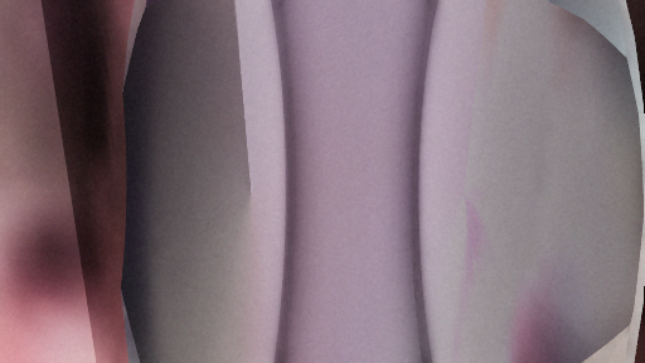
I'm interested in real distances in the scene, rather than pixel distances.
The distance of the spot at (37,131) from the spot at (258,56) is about 21 mm.
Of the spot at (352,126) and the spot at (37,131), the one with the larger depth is the spot at (352,126).
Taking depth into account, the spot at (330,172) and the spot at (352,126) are 7 mm apart.
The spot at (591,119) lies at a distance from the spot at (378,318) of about 43 mm.
